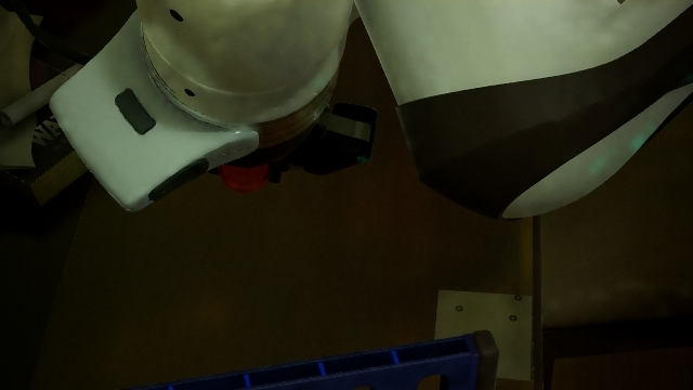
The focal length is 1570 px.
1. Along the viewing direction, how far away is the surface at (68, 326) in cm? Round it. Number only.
107
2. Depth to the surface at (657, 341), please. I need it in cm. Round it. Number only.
162
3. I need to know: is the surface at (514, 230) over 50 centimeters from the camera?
Yes.
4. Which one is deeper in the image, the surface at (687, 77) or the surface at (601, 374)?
surface at (601, 374)
